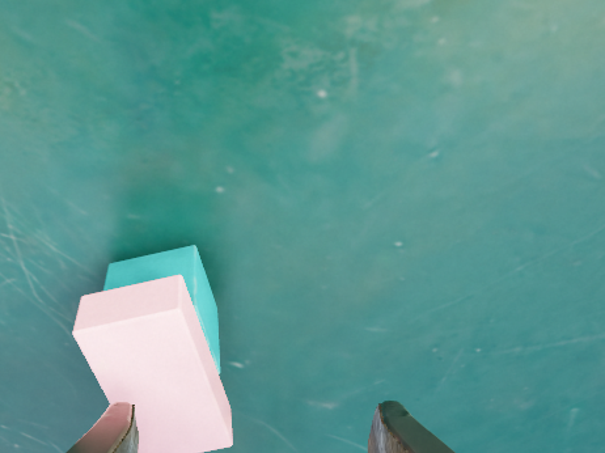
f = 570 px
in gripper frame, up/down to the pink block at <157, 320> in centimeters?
Moving 1.2 cm up aligns it.
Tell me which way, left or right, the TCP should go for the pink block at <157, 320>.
The answer is left.
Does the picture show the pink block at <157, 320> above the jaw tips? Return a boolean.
True.
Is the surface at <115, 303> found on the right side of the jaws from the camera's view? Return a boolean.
false
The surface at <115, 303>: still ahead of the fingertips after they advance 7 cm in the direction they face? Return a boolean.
false
